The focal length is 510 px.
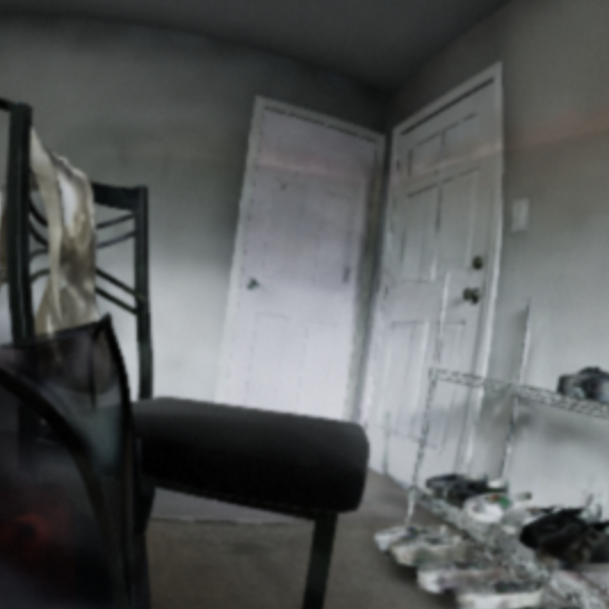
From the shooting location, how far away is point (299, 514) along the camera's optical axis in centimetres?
52.2

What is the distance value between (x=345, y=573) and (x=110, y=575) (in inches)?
46.96

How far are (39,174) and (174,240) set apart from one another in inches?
80.75

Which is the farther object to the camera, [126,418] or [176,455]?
[176,455]

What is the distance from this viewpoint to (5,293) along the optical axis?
7.604ft

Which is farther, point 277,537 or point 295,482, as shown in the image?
point 277,537

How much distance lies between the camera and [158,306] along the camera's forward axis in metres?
2.645

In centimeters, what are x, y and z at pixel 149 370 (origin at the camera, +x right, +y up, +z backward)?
(-31.1, -12.8, -97.8)

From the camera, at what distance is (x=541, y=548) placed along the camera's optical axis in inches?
39.38

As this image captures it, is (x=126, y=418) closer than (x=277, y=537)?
Yes

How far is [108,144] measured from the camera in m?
2.569

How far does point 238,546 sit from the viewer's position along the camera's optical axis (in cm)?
135.2

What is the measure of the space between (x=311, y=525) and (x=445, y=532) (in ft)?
1.621

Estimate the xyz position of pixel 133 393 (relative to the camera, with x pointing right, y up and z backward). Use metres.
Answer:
(-0.914, -0.458, -2.567)

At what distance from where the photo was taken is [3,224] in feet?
2.460

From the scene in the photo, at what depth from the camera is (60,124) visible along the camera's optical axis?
2.466m

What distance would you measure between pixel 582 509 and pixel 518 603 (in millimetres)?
324

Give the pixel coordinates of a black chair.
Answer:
(249, 443)
